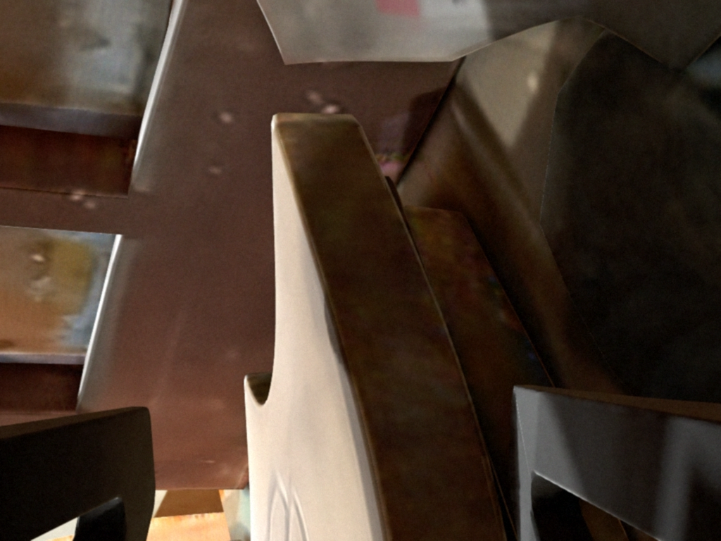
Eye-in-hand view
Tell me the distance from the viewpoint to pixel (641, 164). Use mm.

Around 151 millimetres.

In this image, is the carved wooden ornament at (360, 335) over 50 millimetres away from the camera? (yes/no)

Yes

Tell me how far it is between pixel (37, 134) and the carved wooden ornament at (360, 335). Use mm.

roughly 155 millimetres

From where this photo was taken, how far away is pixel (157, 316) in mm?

274 millimetres from the camera.

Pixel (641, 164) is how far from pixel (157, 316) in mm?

171 millimetres or so.

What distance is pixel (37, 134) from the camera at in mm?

I'd say 238 millimetres.

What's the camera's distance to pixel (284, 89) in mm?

That's 212 millimetres.

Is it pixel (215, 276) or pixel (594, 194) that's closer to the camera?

Should be pixel (594, 194).

